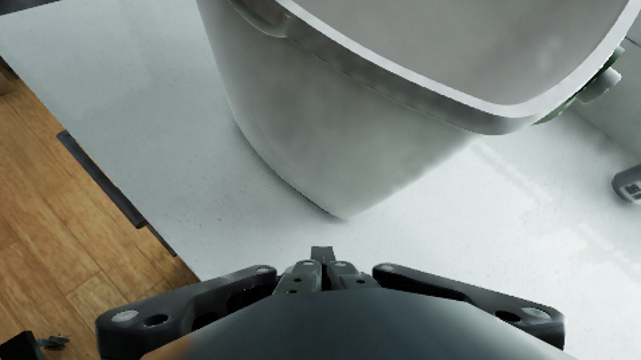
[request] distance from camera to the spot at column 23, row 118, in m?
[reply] 1.195 m
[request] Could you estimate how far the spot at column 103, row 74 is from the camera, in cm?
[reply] 31.2 cm
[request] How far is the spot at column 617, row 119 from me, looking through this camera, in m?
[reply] 0.464 m
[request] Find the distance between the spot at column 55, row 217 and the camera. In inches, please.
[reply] 40.0 in
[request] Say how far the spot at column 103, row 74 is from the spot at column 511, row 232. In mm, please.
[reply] 528 mm
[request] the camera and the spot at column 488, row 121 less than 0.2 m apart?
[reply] Yep
